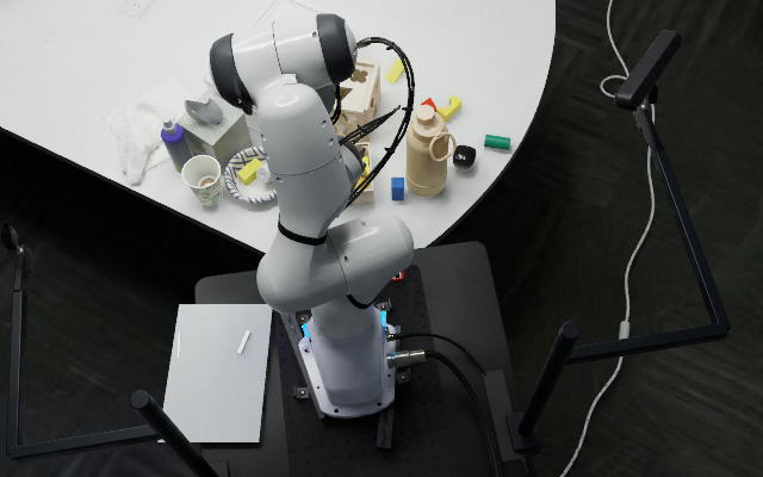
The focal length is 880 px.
How wide is the paper cup, so I know how far to open the claw? Report lengths in centimeters. No need to be exact.
8 cm
Measure the paper cup for me, longest side. Report lengths in centimeters. No need to be exact.
12 cm
Along the viewing direction, how far away is the paper cup? Report lengths in centimeters. No need to be exact.
201 cm
